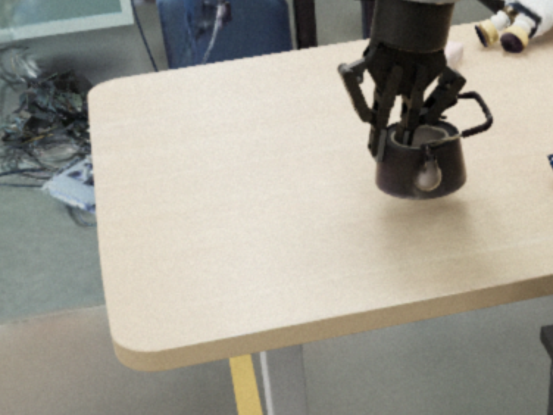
Measured in 3D, the distance from the black teapot near (x=441, y=143) to the surface at (x=475, y=40) is 21 inches.
Measured in 3D, the distance from the surface at (x=293, y=68) to the surface at (x=322, y=299) is 24 inches.
Measured in 3D, the distance from the surface at (x=512, y=200) to the surface at (x=437, y=249) is 5 inches.
Measured in 3D, the distance from the surface at (x=543, y=281) to the surface at (x=300, y=136) is 16 inches.
The photo places the black teapot near (x=441, y=143) at a depth of 39 inches.
